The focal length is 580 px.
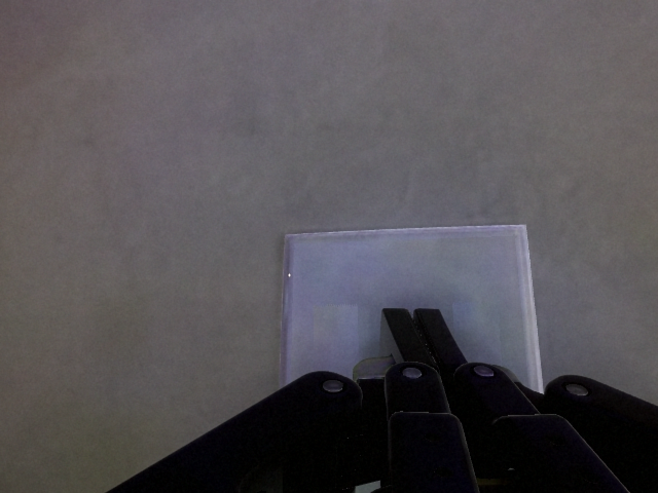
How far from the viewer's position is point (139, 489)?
0.286 ft

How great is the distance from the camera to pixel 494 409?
11.3 centimetres

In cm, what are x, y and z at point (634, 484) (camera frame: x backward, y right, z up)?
(-12.0, 6.3, -4.9)

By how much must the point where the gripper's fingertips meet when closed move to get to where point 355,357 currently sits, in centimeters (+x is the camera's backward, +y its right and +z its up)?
(-1.2, -1.5, -0.8)

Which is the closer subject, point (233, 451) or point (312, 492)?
point (233, 451)

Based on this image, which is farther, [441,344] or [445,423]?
[441,344]

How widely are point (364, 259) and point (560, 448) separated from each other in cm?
10.5

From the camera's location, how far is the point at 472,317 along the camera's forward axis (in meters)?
0.182

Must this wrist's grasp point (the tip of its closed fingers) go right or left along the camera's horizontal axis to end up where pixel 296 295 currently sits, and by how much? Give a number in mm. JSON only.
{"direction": "left", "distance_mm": 34}

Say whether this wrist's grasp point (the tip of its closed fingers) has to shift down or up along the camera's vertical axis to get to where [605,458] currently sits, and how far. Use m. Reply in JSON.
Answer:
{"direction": "down", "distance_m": 0.018}

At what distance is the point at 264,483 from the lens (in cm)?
10.0

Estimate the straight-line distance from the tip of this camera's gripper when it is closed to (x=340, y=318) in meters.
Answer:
0.025

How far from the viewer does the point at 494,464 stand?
10.5cm

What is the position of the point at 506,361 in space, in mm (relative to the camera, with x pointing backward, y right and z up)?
(-177, 54, -35)

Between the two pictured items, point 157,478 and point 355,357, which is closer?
point 157,478

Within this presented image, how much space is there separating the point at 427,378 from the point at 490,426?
19 millimetres

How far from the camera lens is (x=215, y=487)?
8.8 cm

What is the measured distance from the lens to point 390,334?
0.505ft

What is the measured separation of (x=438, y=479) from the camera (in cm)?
8.4

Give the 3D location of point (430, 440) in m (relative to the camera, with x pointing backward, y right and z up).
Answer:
(-0.095, 0.016, -0.032)

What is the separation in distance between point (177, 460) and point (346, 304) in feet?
0.330

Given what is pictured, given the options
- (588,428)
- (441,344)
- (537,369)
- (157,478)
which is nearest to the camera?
(157,478)

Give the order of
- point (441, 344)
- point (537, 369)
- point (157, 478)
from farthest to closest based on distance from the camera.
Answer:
point (537, 369)
point (441, 344)
point (157, 478)

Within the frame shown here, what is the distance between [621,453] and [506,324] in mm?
62

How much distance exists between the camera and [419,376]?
124 millimetres

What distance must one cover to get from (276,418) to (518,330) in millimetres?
99

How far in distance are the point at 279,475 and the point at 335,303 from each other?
89 mm
